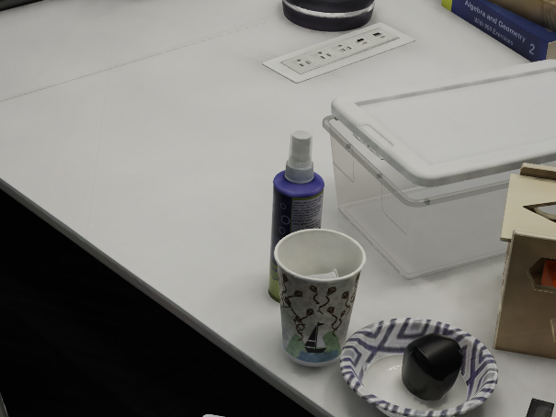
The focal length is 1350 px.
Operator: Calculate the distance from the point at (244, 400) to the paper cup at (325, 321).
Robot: Roughly 1.08 m in a straight line.
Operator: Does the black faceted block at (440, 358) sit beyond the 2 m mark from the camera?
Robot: No
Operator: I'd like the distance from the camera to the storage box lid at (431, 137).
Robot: Roughly 1.47 m from the viewpoint.
